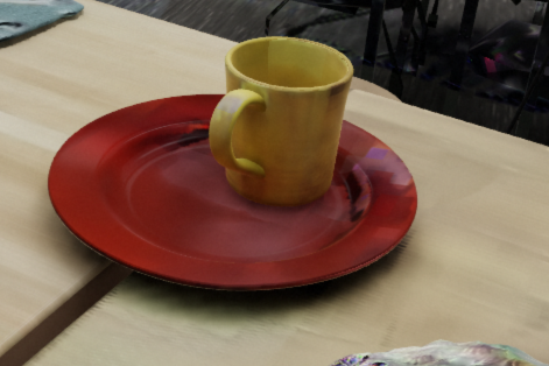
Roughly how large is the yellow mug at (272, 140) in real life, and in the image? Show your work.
Real size ~ 12.8 cm
Opposite edges: (260, 203), (293, 37)
Size in pixels = sqrt((293 - 260)**2 + (203 - 37)**2) = 169 px
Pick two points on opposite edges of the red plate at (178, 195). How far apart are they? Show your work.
Real size ~ 25.4 cm
Opposite edges: (53, 157), (406, 233)
Size in pixels = sqrt((406 - 53)**2 + (233 - 157)**2) = 361 px
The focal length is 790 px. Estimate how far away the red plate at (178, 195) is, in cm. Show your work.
Depth = focal length * real size / size in pixels = 790 * 25.4 / 361 = 55.6 cm
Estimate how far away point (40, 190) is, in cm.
57.1
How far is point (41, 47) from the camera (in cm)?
77.3
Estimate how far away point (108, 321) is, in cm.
46.7
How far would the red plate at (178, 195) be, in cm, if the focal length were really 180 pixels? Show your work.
Depth = focal length * real size / size in pixels = 180 * 25.4 / 361 = 12.7 cm
